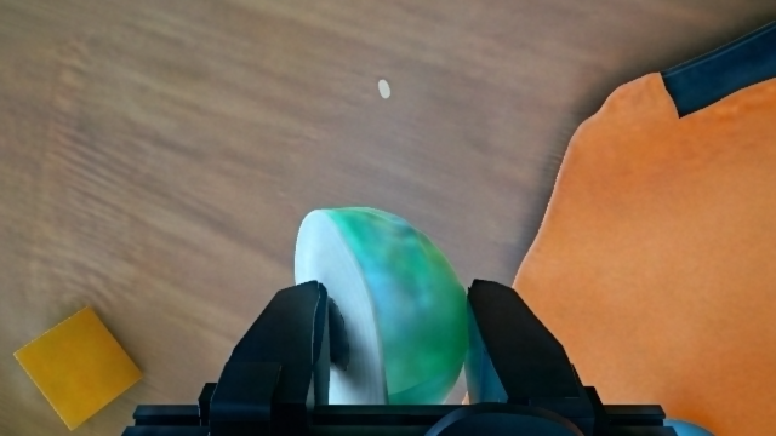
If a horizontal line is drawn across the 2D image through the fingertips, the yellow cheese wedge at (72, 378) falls below it.
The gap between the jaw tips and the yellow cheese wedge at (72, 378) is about 167 mm.
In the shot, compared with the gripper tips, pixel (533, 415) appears lower.
